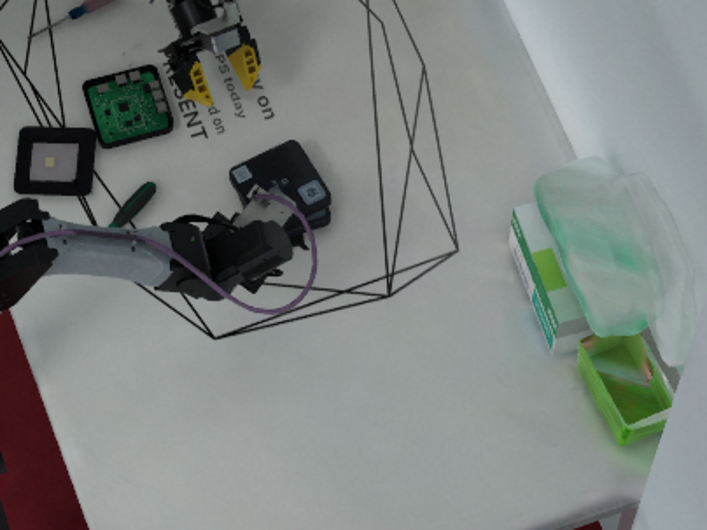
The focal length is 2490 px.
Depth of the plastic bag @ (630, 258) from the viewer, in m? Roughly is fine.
3.2 metres.
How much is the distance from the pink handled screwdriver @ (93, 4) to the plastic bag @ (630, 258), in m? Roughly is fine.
0.9 metres.
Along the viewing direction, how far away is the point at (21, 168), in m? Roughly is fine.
3.5 metres.
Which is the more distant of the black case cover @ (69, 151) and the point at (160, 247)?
The black case cover @ (69, 151).
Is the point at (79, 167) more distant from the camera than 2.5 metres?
Yes.
